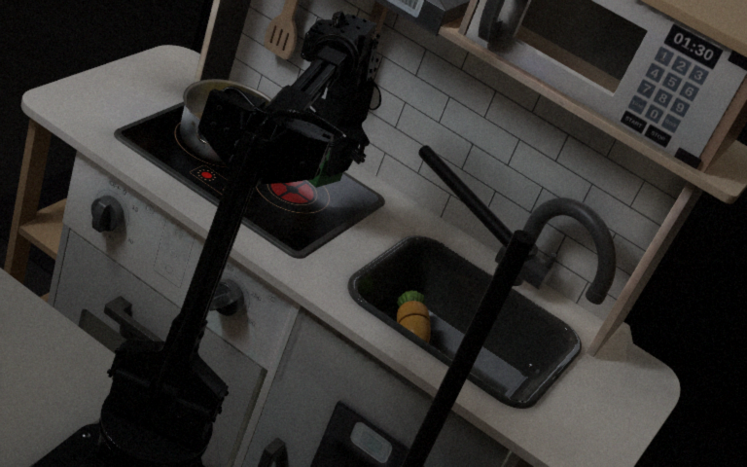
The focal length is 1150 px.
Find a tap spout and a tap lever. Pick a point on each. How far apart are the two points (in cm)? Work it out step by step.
Tap spout: pixel (606, 243), depth: about 123.8 cm
Tap lever: pixel (538, 283), depth: about 132.5 cm
Gap in the image plane: about 7.6 cm
Depth gap = 132.5 - 123.8 = 8.7 cm
Distance = sqrt(gap in the image plane^2 + depth gap^2) = sqrt(7.6^2 + 8.7^2) = 11.6 cm
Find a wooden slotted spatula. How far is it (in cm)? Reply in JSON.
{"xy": [283, 26], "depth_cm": 141.3}
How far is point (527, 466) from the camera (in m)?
1.279
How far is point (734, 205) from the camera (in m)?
1.975
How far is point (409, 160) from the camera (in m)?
1.412
